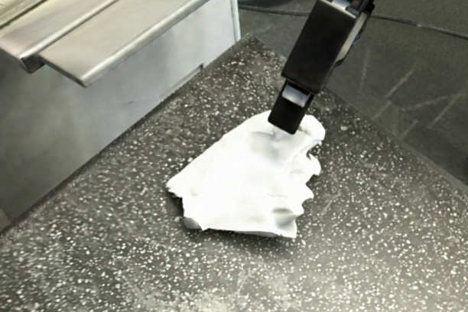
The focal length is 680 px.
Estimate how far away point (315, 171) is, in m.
0.532
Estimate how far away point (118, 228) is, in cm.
51.5
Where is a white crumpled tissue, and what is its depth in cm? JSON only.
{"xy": [251, 179], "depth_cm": 49.6}
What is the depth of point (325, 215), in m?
0.521
